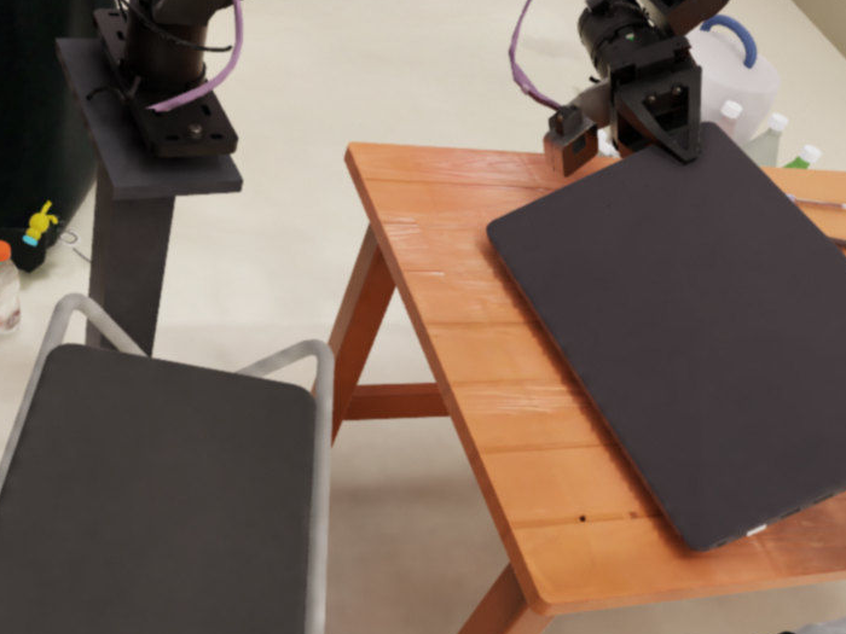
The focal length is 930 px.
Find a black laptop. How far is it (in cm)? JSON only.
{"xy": [803, 396], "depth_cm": 61.1}
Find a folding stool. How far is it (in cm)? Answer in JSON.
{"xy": [71, 547], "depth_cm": 60.1}
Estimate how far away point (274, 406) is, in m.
0.723
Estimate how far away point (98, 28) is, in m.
0.781
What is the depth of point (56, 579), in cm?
58.4
